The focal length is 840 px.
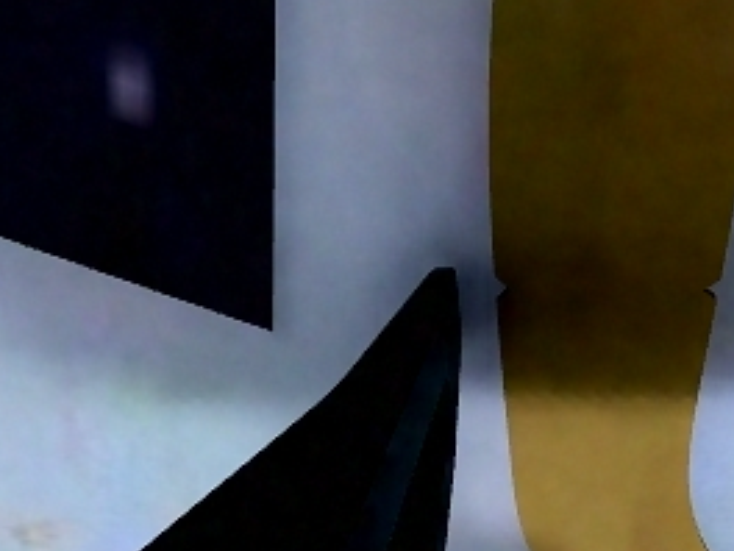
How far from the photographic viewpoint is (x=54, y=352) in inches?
5.34

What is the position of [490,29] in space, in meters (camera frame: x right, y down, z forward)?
(0.013, -0.026, 0.088)

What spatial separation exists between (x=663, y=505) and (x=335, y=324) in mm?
66

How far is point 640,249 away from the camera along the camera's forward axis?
10.3cm

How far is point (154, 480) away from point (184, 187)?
0.067 meters

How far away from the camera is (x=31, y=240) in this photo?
119 millimetres

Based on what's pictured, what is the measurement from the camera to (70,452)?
0.153m

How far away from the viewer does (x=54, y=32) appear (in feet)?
0.316

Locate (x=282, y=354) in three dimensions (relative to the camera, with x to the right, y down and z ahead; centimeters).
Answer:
(-1.1, 1.1, 12.9)

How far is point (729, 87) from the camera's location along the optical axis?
0.279 feet

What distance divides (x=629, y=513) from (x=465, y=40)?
93mm

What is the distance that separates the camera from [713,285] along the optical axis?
0.352ft

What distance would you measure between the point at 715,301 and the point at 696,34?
40 millimetres

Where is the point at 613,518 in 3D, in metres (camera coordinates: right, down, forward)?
(0.044, 0.043, 0.145)

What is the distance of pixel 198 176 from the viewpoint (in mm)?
107

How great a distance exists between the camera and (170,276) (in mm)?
120
